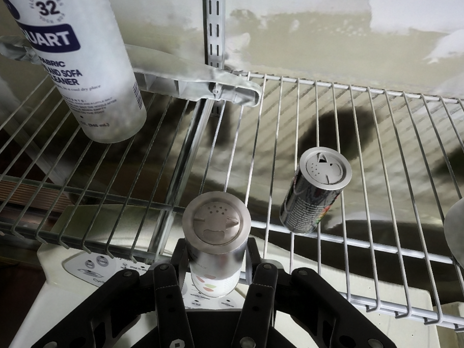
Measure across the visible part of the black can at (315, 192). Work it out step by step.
True size ≈ 3.8 cm
Edge pixels: (293, 176), (332, 204)
Size in the image = √((332 − 293)² + (204 − 176)²) = 48 px
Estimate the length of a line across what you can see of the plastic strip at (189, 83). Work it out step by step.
True size ≈ 5.5 cm
Edge pixels: (186, 99), (194, 61)
Size in the image = √((194 − 186)² + (99 − 61)²) = 39 px
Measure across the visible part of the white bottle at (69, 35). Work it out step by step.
True size ≈ 7.9 cm
Edge pixels: (37, 56), (112, 9)
Size in the image = √((112 − 37)² + (56 − 9)²) = 89 px
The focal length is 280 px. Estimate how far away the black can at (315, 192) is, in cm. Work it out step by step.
Distance from the camera = focal length × true size / size in the image = 280 × 3.8 / 48 = 22.2 cm
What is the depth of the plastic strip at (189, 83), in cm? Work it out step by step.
Distance from the camera = focal length × true size / size in the image = 280 × 5.5 / 39 = 39.5 cm
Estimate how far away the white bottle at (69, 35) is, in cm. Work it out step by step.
Distance from the camera = focal length × true size / size in the image = 280 × 7.9 / 89 = 24.9 cm
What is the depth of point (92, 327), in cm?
11.8
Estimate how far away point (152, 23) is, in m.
0.428
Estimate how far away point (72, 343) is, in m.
0.105
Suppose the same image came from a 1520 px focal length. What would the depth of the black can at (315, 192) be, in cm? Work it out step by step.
Distance from the camera = focal length × true size / size in the image = 1520 × 3.8 / 48 = 120.3 cm
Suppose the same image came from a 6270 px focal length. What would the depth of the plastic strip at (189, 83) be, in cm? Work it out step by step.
Distance from the camera = focal length × true size / size in the image = 6270 × 5.5 / 39 = 884.2 cm
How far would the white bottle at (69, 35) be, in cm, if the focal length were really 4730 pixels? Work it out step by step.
Distance from the camera = focal length × true size / size in the image = 4730 × 7.9 / 89 = 419.9 cm
